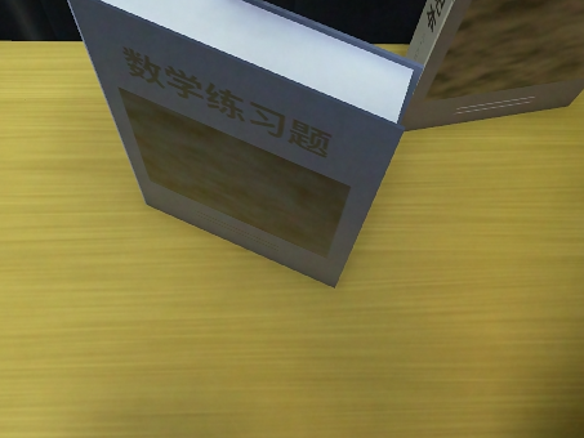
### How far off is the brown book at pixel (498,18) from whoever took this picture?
425 mm

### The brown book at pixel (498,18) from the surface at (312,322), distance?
251 mm

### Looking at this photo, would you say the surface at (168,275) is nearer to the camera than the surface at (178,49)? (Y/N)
N

